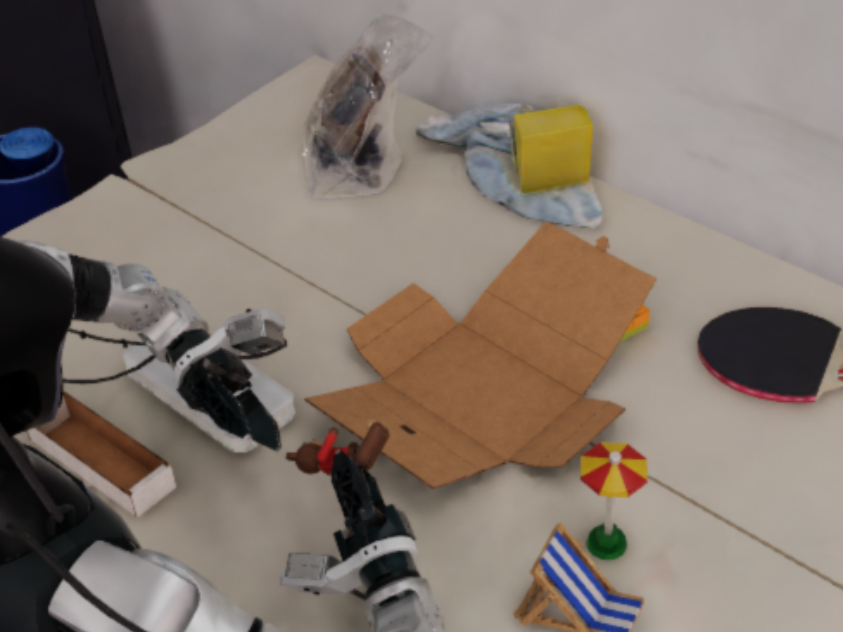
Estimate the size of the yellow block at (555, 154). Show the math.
Physical size ~ 10.9 cm
Opposite edges: (548, 109), (561, 186)
Size in pixels = sqrt((561 - 548)**2 + (186 - 109)**2) = 78 px
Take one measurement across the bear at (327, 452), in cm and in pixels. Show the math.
Physical size ~ 9.4 cm
Opposite edges: (288, 460), (386, 441)
Size in pixels = sqrt((386 - 288)**2 + (460 - 441)**2) = 100 px
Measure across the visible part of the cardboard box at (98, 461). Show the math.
Physical size ~ 6.2 cm
Opposite edges: (86, 479), (122, 430)
Size in pixels = sqrt((122 - 86)**2 + (479 - 430)**2) = 61 px
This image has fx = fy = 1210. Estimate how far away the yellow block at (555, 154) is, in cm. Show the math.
Depth = focal length * physical size / size in pixels = 1210 * 10.9 / 78 = 169.1 cm
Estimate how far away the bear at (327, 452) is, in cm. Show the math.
Depth = focal length * physical size / size in pixels = 1210 * 9.4 / 100 = 113.7 cm
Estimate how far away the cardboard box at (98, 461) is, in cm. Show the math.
Depth = focal length * physical size / size in pixels = 1210 * 6.2 / 61 = 123.0 cm
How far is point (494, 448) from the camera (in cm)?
131.5
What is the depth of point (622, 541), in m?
1.220
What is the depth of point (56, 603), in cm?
80.5
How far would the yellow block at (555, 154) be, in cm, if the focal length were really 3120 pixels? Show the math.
Depth = focal length * physical size / size in pixels = 3120 * 10.9 / 78 = 436.0 cm
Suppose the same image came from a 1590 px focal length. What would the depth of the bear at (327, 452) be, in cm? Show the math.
Depth = focal length * physical size / size in pixels = 1590 * 9.4 / 100 = 149.5 cm
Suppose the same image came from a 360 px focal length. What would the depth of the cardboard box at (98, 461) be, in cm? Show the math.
Depth = focal length * physical size / size in pixels = 360 * 6.2 / 61 = 36.6 cm
